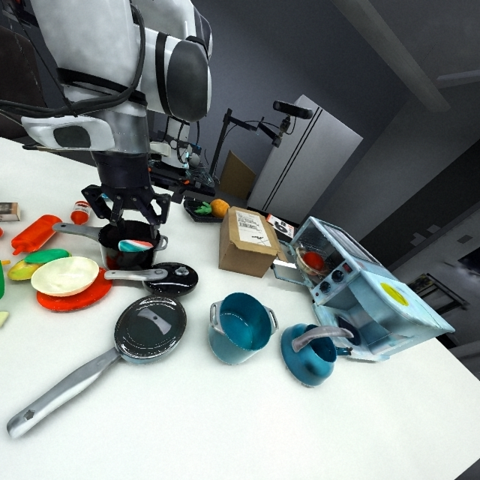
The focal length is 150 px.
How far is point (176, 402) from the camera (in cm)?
23.9
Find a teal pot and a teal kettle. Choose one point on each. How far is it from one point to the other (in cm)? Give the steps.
Teal pot: at (242, 314), depth ≈ 38.5 cm
Teal kettle: at (313, 343), depth ≈ 41.4 cm
Difference across the image ≈ 20.9 cm
Depth difference = 41.4 - 38.5 = 2.9 cm
Straight-line distance = √(difference across the image² + depth difference²) = √(20.9² + 2.9²) = 21.1 cm
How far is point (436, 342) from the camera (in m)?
0.68
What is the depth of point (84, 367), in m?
0.21
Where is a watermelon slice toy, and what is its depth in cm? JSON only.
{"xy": [125, 245], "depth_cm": 30.7}
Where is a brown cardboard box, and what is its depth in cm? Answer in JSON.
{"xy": [241, 247], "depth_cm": 42.4}
